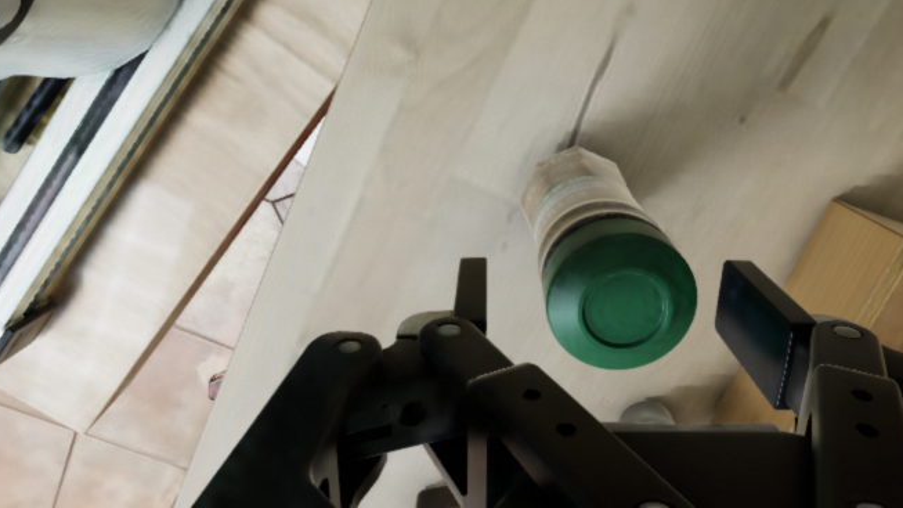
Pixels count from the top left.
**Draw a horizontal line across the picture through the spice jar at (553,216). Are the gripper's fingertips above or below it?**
The gripper's fingertips appear below the spice jar at (553,216) in the picture.

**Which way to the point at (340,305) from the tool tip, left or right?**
Easy: left.

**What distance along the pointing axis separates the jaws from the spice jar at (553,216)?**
It's 2.6 cm.

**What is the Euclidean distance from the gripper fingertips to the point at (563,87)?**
The gap is 11.3 cm.

